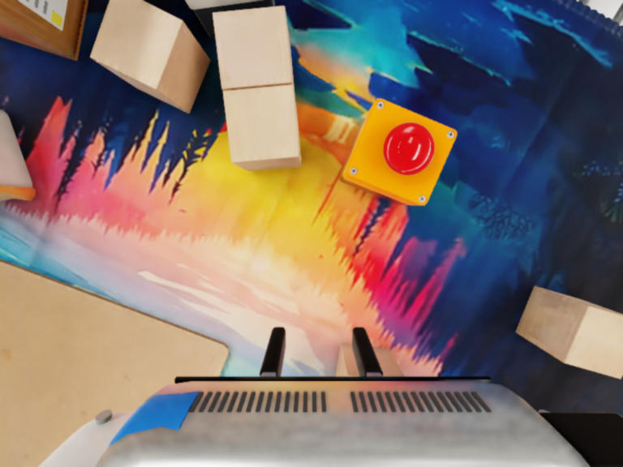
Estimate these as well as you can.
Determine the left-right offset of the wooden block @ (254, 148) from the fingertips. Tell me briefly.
Estimate: 0.054 meters to the left.

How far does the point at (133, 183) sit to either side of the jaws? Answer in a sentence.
That's 0.199 meters to the left.

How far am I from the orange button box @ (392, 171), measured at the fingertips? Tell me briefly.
roughly 0.146 meters

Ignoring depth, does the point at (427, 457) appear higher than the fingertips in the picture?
No.

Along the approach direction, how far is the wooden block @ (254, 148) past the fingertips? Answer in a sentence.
The wooden block @ (254, 148) is 0.047 meters ahead.

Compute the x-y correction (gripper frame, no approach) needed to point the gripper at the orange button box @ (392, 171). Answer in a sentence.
Shift 0.063 meters to the right and 0.125 meters up.

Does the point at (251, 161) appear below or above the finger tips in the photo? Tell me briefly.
In the photo, the point at (251, 161) is above the finger tips.

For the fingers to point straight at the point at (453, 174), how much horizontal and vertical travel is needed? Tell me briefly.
0.148 meters to the right and 0.127 meters up.

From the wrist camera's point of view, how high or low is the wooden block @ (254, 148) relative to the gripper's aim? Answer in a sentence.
Nudge it 0.144 meters up.

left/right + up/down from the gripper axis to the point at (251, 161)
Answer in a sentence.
In the end effector's frame, pointing the fingers straight at the point at (251, 161) calls for a shift of 0.057 meters to the left and 0.133 meters up.

